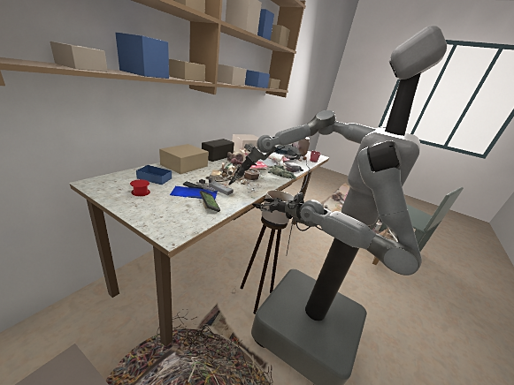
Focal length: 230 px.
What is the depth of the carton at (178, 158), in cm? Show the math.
Physical span ≈ 32.3 cm
Endpoints: (160, 162), (208, 154)
Apparent span = √((208 − 160)² + (162 − 154)²) = 49 px
Depth = focal length × physical span ÷ apparent span = 230 × 32.3 ÷ 49 = 151.6 cm
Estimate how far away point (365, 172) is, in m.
0.796
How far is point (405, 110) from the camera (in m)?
0.880
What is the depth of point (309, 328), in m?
1.391
